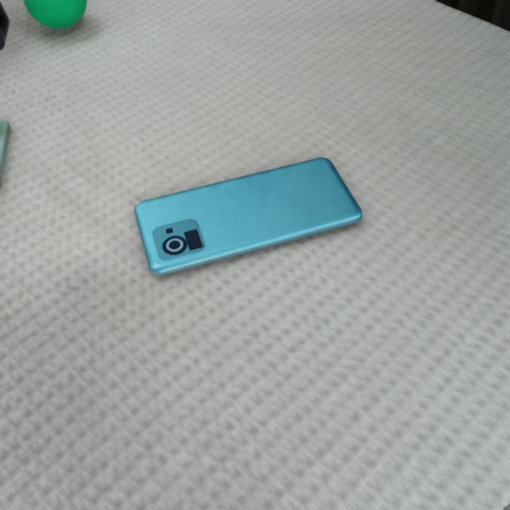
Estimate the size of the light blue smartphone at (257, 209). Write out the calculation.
Real size ≈ 16.1 cm
Endpoints: (141, 241), (346, 186)
Size in pixels = √((346 − 141)² + (241 − 186)²) = 212 px
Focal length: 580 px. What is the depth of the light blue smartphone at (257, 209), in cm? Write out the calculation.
Distance = focal length × real size / size in pixels = 580 × 16.1 / 212 = 44.0 cm
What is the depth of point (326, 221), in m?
0.430
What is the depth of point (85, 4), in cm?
61.9
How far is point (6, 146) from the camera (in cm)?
50.7
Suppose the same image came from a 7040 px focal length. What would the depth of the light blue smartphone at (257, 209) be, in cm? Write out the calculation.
Distance = focal length × real size / size in pixels = 7040 × 16.1 / 212 = 534.6 cm
